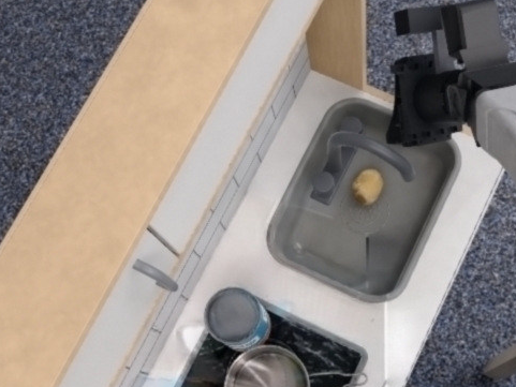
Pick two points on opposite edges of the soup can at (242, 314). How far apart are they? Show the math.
True size ~ 6.2 cm
Edges: (217, 340), (257, 300)
Apparent size = sqrt((257 - 217)**2 + (340 - 300)**2) = 57 px
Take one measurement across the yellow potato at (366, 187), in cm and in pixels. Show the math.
True size ~ 4.9 cm
Edges: (356, 200), (379, 172)
Apparent size = sqrt((379 - 356)**2 + (200 - 172)**2) = 36 px
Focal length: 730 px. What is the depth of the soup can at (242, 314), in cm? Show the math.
Distance from the camera = focal length * true size / apparent size = 730 * 6.2 / 57 = 79.4 cm
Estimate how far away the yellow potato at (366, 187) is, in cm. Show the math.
Distance from the camera = focal length * true size / apparent size = 730 * 4.9 / 36 = 99.4 cm
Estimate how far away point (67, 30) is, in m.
1.60
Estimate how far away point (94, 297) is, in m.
0.47
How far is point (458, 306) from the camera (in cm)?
141.4
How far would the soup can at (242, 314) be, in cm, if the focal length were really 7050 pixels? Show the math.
Distance from the camera = focal length * true size / apparent size = 7050 * 6.2 / 57 = 766.8 cm
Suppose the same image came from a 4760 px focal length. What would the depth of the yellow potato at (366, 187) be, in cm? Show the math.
Distance from the camera = focal length * true size / apparent size = 4760 * 4.9 / 36 = 647.9 cm
